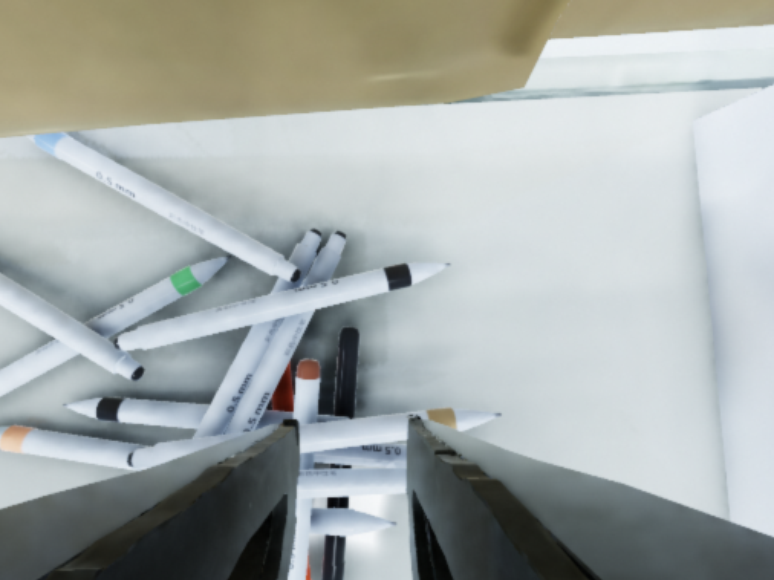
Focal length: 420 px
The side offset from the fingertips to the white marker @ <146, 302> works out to 9.0 centimetres to the left.
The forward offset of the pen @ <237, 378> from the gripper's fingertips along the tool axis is 8.4 centimetres.
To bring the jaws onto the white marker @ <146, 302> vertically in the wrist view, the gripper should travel 0.4 centimetres up.
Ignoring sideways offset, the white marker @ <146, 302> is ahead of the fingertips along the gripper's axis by 9.9 centimetres.
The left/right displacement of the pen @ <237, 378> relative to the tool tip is 4.9 centimetres to the left.
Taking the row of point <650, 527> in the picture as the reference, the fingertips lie above it.
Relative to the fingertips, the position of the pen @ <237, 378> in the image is higher.
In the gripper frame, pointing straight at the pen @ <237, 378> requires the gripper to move down.
